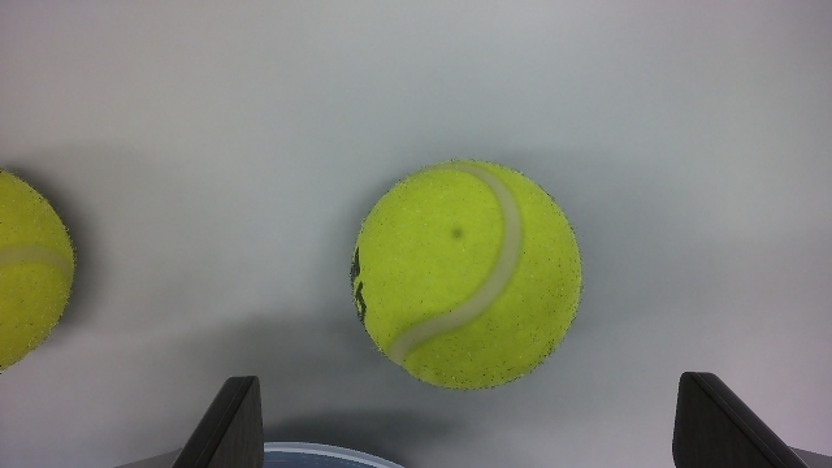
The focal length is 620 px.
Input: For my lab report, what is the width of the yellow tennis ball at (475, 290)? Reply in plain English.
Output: About 63 millimetres, judging by the image.
